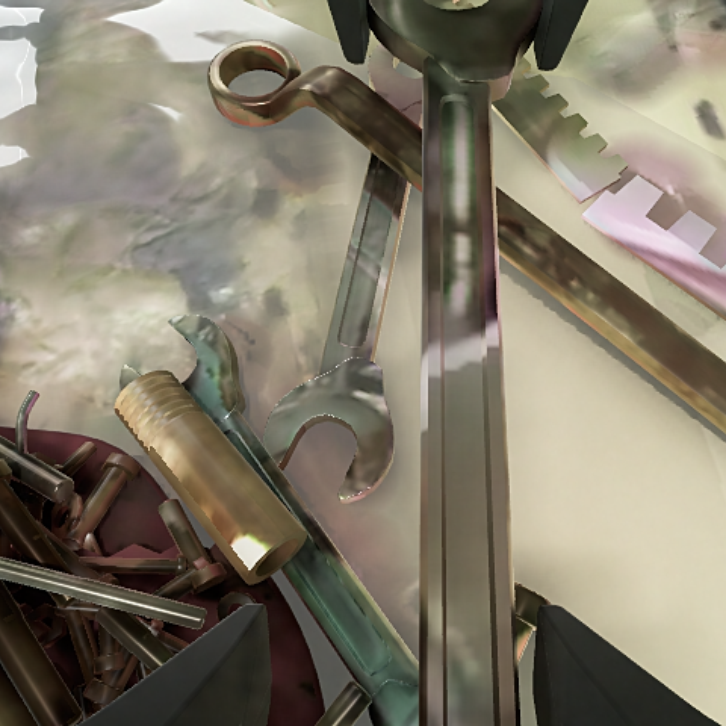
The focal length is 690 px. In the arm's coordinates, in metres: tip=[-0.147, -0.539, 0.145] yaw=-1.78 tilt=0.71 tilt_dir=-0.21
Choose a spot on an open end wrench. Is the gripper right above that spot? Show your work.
Open end wrench: at (363, 283)
Spot straight below the gripper: (404, 645)
Offset right in the picture: about -0.011 m
Offset up in the picture: about 0.095 m
Picture right, in the arm's axes = (cos(yaw), sin(yaw)) = (cos(-1.78), sin(-1.78)) = (-0.208, -0.978)
Picture up, in the arm's axes = (-sin(yaw), cos(yaw)) = (0.978, -0.208)
Move = offset right * picture right + offset up * picture up = -0.011 * (-0.208, -0.978) + 0.095 * (0.978, -0.208) = (0.095, -0.009) m
New position = tip + move = (-0.147, -0.539) + (0.095, -0.009) = (-0.052, -0.548) m
Distance to move = sqrt(0.095^2 + (-0.009)^2) = 0.095 m
Lined up (within 0.02 m)? 0.095 >= 0.02, so no
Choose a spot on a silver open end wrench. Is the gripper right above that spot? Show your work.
Silver open end wrench: at (460, 375)
Spot straight below the gripper: (404, 645)
Offset right in the picture: about 0.009 m
Offset up in the picture: about 0.035 m
Picture right, in the arm's axes = (cos(yaw), sin(yaw)) = (cos(-1.78), sin(-1.78)) = (-0.208, -0.978)
Picture up, in the arm's axes = (-sin(yaw), cos(yaw)) = (0.978, -0.208)
Move = offset right * picture right + offset up * picture up = 0.009 * (-0.208, -0.978) + 0.035 * (0.978, -0.208) = (0.032, -0.016) m
New position = tip + move = (-0.147, -0.539) + (0.032, -0.016) = (-0.115, -0.555) m
Distance to move = sqrt(0.032^2 + (-0.016)^2) = 0.036 m
Lined up (within 0.02 m)? 0.036 >= 0.02, so no
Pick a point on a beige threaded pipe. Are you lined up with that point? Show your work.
Beige threaded pipe: at (215, 490)
Spot straight below the gripper: (404, 645)
Offset right in the picture: about -0.041 m
Offset up in the picture: about 0.031 m
Picture right, in the arm's axes = (cos(yaw), sin(yaw)) = (cos(-1.78), sin(-1.78)) = (-0.208, -0.978)
Picture up, in the arm's axes = (-sin(yaw), cos(yaw)) = (0.978, -0.208)
Move = offset right * picture right + offset up * picture up = -0.041 * (-0.208, -0.978) + 0.031 * (0.978, -0.208) = (0.039, 0.034) m
New position = tip + move = (-0.147, -0.539) + (0.039, 0.034) = (-0.108, -0.505) m
Distance to move = sqrt(0.039^2 + 0.034^2) = 0.052 m
Lined up (within 0.02 m)? 0.052 >= 0.02, so no
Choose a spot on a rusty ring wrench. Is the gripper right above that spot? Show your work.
Rusty ring wrench: at (561, 273)
Spot straight below the gripper: (404, 645)
Offset right in the picture: about 0.042 m
Offset up in the picture: about 0.091 m
Picture right, in the arm's axes = (cos(yaw), sin(yaw)) = (cos(-1.78), sin(-1.78)) = (-0.208, -0.978)
Picture up, in the arm's axes = (-sin(yaw), cos(yaw)) = (0.978, -0.208)
Move = offset right * picture right + offset up * picture up = 0.042 * (-0.208, -0.978) + 0.091 * (0.978, -0.208) = (0.080, -0.060) m
New position = tip + move = (-0.147, -0.539) + (0.080, -0.060) = (-0.067, -0.599) m
Distance to move = sqrt(0.080^2 + (-0.060)^2) = 0.100 m
Lined up (within 0.02 m)? 0.100 >= 0.02, so no
